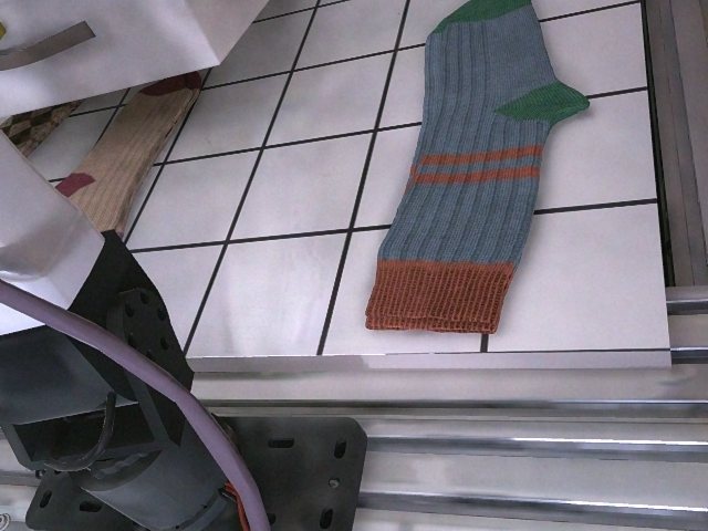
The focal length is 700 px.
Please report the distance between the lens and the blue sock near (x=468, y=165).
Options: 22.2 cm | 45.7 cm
45.7 cm
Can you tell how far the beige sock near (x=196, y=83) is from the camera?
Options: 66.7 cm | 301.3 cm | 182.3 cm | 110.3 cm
66.7 cm
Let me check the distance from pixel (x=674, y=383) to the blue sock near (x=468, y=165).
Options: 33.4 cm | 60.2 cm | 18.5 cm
18.5 cm
